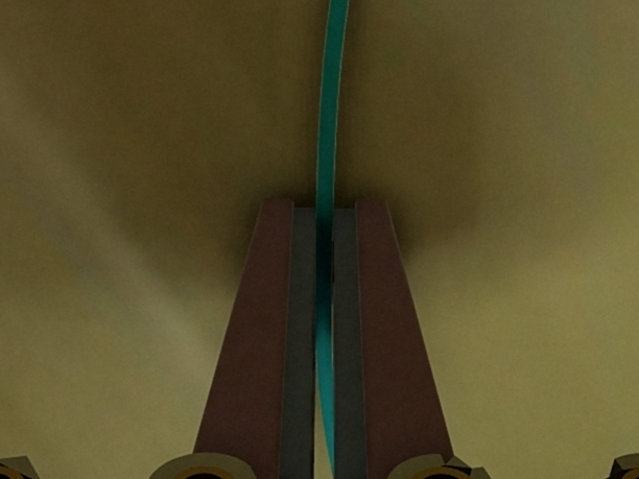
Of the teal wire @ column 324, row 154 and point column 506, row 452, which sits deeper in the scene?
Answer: Point column 506, row 452
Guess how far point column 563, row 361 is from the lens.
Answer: Roughly 18.7 centimetres
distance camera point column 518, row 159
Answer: Roughly 17.3 centimetres
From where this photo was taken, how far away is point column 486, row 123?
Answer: Roughly 17.1 centimetres
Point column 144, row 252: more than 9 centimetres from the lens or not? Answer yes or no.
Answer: Yes
